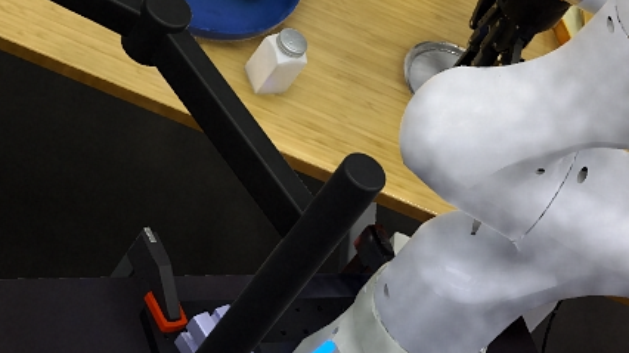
Measured along its longest side, the white shaker located at <263, 65> is about 0.08 metres.
Width-wise, the white shaker located at <263, 65> comes in at 0.05 metres.
The estimated depth of the white shaker located at <263, 65> from the camera is 2.22 metres.
